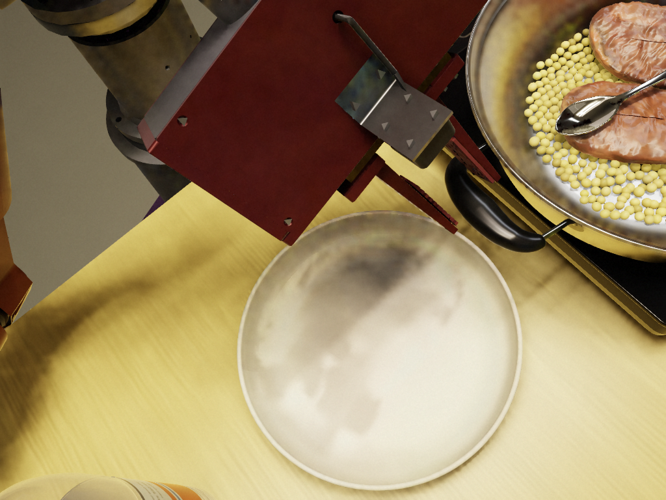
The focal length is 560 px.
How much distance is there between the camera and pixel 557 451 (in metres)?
0.392

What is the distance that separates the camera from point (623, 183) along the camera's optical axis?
0.405m

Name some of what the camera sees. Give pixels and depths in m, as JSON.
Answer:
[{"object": "white plate", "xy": [406, 320], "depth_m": 0.445}, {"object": "silver spoon", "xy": [596, 110], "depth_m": 0.411}]

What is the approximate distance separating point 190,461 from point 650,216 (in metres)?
0.381

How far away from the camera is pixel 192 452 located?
0.433 m

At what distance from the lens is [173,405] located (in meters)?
0.452

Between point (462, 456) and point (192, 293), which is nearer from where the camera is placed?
point (462, 456)

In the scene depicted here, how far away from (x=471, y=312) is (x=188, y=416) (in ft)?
0.782

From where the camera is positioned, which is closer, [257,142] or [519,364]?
[257,142]

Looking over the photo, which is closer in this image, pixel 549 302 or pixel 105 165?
pixel 549 302

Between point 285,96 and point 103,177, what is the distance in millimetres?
1409

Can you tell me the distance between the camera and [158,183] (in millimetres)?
616

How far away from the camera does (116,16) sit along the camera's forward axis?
0.424 meters

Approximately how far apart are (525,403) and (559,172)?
17.2 centimetres

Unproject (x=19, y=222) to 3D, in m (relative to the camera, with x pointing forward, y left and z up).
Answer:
(1.495, 0.837, 0.074)

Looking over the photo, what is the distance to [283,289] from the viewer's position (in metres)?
0.467

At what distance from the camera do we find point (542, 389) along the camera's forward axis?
41.0cm

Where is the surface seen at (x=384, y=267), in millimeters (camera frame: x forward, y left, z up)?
(467, -43, -15)
